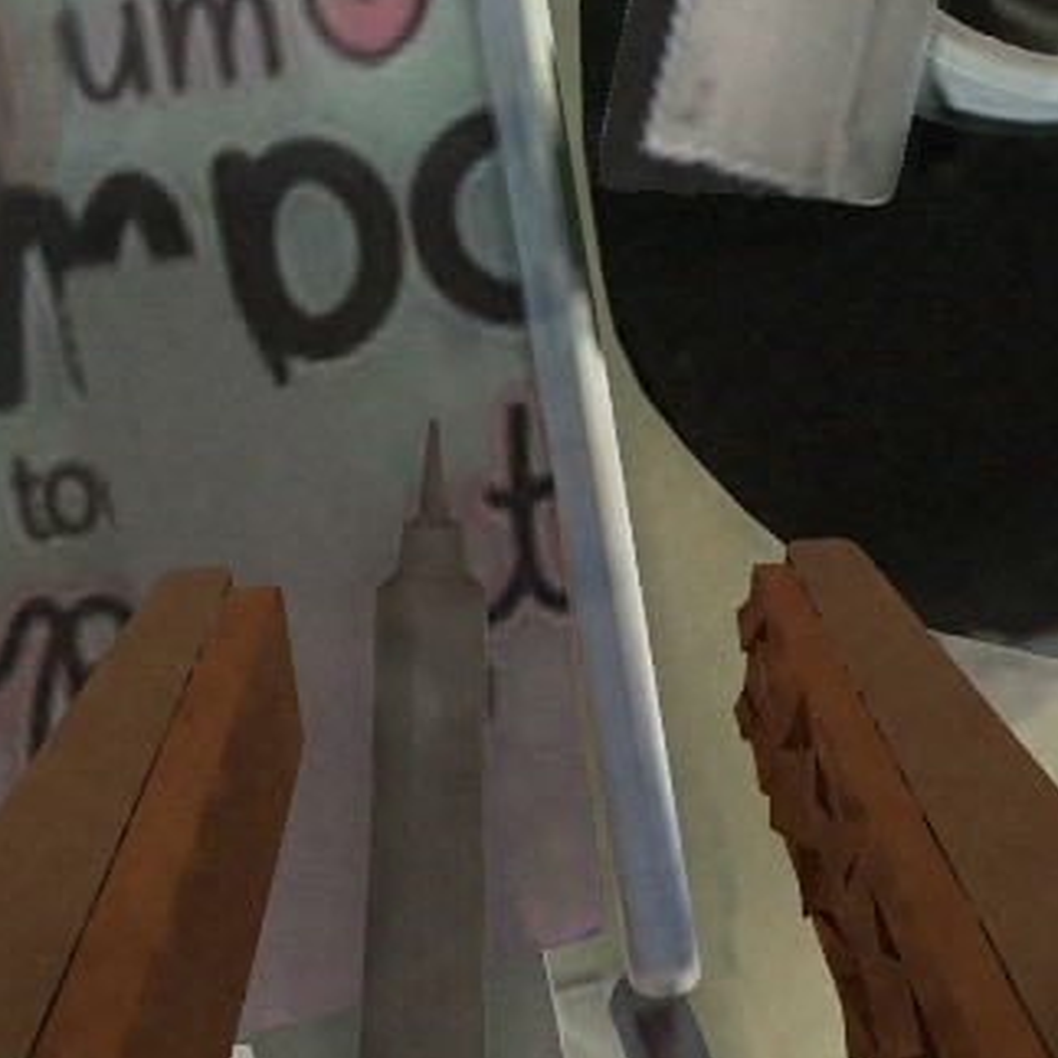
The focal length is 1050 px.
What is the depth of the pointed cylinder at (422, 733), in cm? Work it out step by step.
True size ≈ 8.0 cm
Edges: (422, 465), (422, 1057)
Size in pixels = 1057 - 465 = 592 px
Depth = focal length · true size / size in pixels = 1050 · 8.0 / 592 = 14.2 cm
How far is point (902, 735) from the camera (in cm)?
4.7
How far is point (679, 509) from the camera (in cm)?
15.4
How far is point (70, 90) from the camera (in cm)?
14.5
